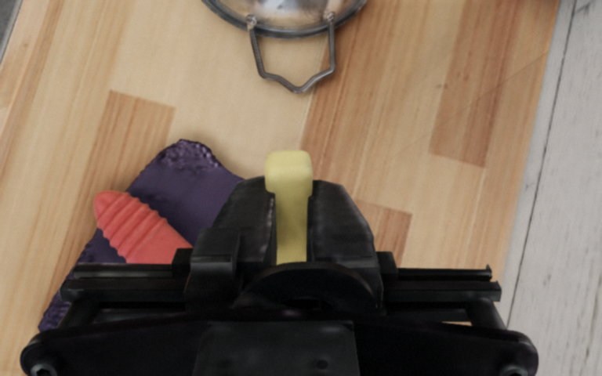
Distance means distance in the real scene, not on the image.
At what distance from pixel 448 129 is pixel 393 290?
0.151 metres

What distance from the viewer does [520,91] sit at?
0.257 meters

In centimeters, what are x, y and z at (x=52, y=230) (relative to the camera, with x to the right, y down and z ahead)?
(-11.0, 1.9, 22.8)

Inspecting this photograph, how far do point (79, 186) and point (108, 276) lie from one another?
12.4 centimetres

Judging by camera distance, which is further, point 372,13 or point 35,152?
point 372,13

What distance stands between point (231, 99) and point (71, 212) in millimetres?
88

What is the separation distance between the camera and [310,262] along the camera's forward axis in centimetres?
10.4

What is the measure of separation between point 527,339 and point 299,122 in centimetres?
16.1

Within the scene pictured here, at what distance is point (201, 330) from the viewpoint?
0.097 meters

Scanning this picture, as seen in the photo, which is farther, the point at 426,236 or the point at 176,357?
the point at 426,236

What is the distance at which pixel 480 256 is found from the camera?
24.8 cm

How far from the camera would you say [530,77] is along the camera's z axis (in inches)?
10.15

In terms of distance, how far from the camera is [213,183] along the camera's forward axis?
22.9cm

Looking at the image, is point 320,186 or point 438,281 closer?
point 438,281

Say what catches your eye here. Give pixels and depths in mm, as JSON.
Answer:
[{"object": "silver vessel", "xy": [324, 13], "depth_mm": 236}]

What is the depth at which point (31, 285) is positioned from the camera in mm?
225

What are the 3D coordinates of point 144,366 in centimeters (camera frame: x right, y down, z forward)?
(-3.1, 3.5, 10.1)

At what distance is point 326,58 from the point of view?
0.810 ft
